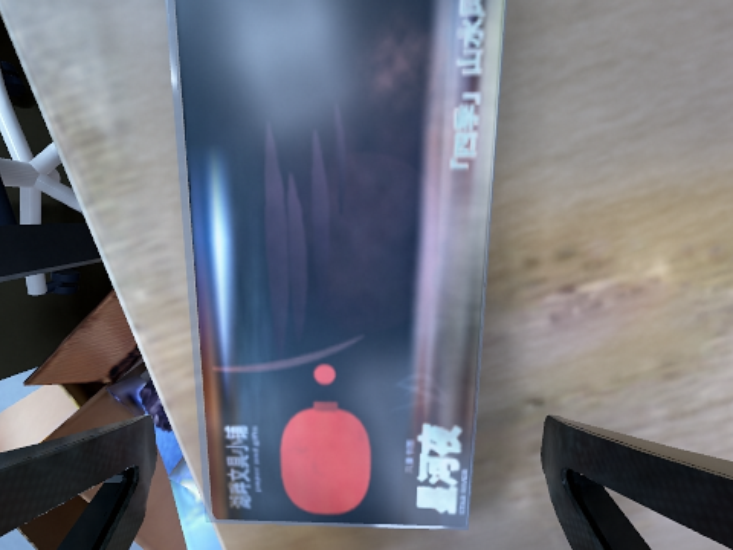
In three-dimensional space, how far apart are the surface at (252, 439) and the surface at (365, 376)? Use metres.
0.036 metres.

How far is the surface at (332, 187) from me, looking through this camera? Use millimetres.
84 millimetres.

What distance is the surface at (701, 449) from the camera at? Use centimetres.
14.2 centimetres.

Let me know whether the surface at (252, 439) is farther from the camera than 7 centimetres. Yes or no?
Yes.

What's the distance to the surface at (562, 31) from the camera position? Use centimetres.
11.2 centimetres.

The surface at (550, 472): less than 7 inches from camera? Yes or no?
Yes.

